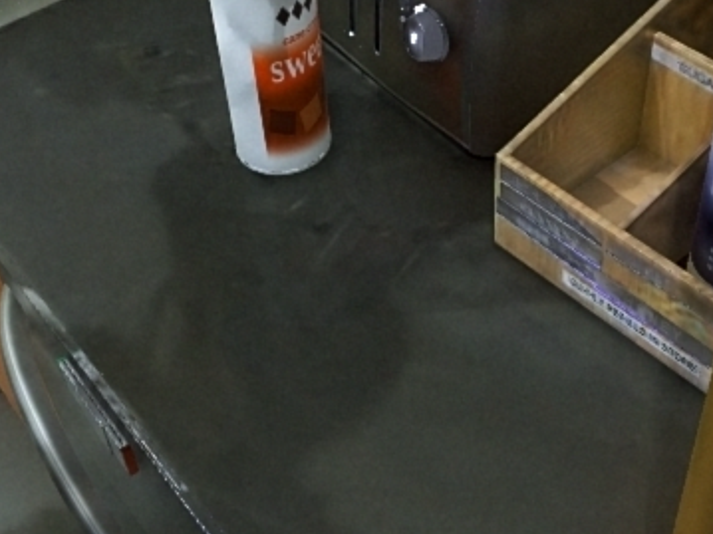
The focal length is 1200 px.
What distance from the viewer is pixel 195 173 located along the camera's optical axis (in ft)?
3.084

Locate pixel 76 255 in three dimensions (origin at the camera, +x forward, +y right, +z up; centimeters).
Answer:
(88.5, -20.8, 0.9)

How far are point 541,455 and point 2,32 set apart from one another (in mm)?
652

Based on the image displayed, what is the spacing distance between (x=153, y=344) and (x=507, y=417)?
24.6cm

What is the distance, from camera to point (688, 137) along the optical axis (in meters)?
0.867

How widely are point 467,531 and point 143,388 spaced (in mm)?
238

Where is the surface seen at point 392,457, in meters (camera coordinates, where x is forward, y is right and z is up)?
(0.742, 0.022, -0.118)

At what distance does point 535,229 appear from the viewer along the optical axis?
811 mm

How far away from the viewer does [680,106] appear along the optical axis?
0.858 meters

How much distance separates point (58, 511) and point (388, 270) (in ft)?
3.488

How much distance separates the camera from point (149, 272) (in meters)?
0.867

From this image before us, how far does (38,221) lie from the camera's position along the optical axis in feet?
2.998

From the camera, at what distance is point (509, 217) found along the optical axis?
0.829 meters

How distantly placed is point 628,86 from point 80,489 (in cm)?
47.9

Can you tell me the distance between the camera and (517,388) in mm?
774

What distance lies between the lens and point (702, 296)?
71.0 cm

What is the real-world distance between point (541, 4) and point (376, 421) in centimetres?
30.0

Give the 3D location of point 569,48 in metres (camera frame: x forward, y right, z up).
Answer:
(0.862, 0.149, 0.153)
